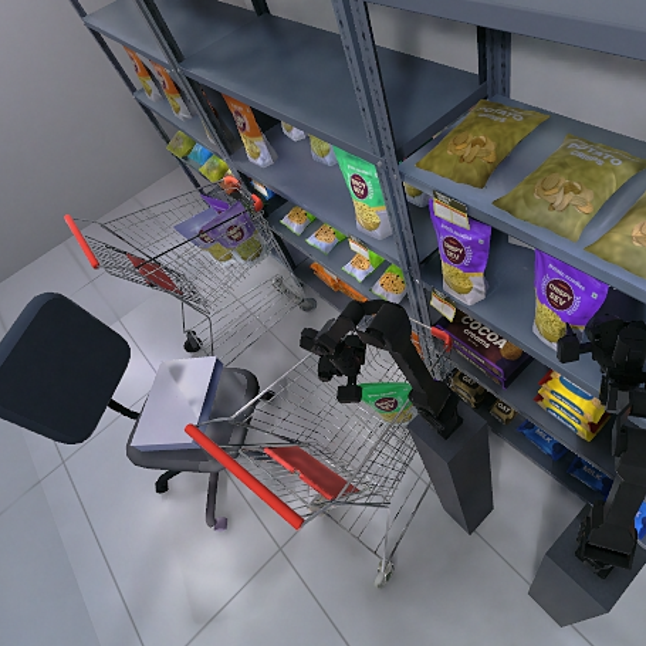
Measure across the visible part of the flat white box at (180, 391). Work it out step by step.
Physical size: about 36.8 cm
Edges: (164, 449), (190, 358)
Size in pixels = sqrt((190 - 164)^2 + (449 - 358)^2) = 95 px
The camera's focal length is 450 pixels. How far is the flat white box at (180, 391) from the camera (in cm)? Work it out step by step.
Distance from the camera = focal length * physical size / size in pixels = 450 * 36.8 / 95 = 174.3 cm
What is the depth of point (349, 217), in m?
1.578
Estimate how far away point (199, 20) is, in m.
1.893
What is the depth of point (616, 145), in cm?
98.7
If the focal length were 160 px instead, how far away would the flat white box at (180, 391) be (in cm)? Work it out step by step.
Distance from the camera = focal length * physical size / size in pixels = 160 * 36.8 / 95 = 62.0 cm
